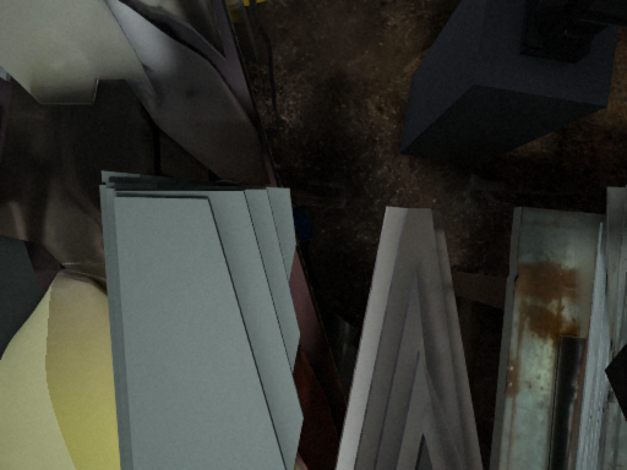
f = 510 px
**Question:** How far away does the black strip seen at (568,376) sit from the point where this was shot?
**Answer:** 51.1 cm

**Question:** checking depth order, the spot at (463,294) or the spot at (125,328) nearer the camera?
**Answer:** the spot at (125,328)

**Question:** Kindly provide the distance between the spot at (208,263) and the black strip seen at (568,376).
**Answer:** 46.3 cm

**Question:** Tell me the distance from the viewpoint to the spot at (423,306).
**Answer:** 19.6 cm

